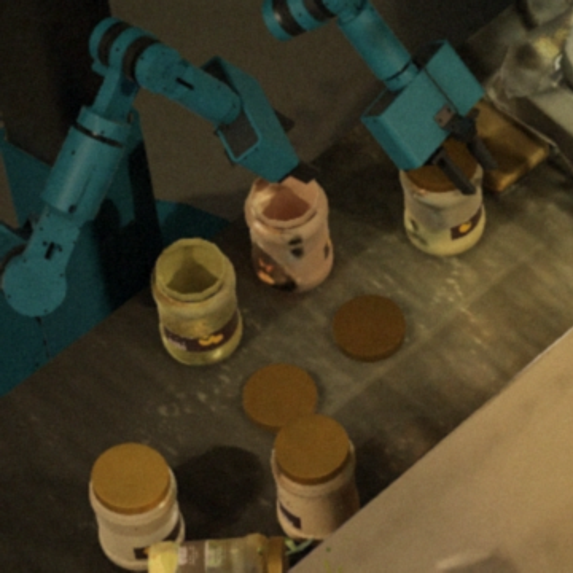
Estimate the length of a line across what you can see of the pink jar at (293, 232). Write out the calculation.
Real size ≈ 9.4 cm
Edge pixels: (251, 237), (327, 229)
Size in pixels = sqrt((327 - 251)^2 + (237 - 229)^2) = 76 px
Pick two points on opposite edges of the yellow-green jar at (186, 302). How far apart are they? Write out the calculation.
Real size ≈ 9.6 cm
Edge pixels: (157, 307), (235, 296)
Size in pixels = sqrt((235 - 157)^2 + (307 - 296)^2) = 79 px
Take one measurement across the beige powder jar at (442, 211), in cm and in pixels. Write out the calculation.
Real size ≈ 9.9 cm
Edge pixels: (404, 215), (483, 208)
Size in pixels = sqrt((483 - 404)^2 + (215 - 208)^2) = 79 px
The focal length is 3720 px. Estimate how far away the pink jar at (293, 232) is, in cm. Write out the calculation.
Distance from the camera = focal length * real size / size in pixels = 3720 * 9.4 / 76 = 460.1 cm
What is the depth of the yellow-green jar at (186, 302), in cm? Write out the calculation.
Distance from the camera = focal length * real size / size in pixels = 3720 * 9.6 / 79 = 452.1 cm
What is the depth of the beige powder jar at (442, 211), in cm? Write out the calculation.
Distance from the camera = focal length * real size / size in pixels = 3720 * 9.9 / 79 = 466.2 cm
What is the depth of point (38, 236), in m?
4.319
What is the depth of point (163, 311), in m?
4.517
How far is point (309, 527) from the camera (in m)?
4.405
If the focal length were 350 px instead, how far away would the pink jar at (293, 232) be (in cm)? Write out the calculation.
Distance from the camera = focal length * real size / size in pixels = 350 * 9.4 / 76 = 43.3 cm
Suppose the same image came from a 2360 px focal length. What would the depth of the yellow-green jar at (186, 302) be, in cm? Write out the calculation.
Distance from the camera = focal length * real size / size in pixels = 2360 * 9.6 / 79 = 286.8 cm
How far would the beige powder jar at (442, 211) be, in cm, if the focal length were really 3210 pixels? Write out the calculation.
Distance from the camera = focal length * real size / size in pixels = 3210 * 9.9 / 79 = 402.3 cm
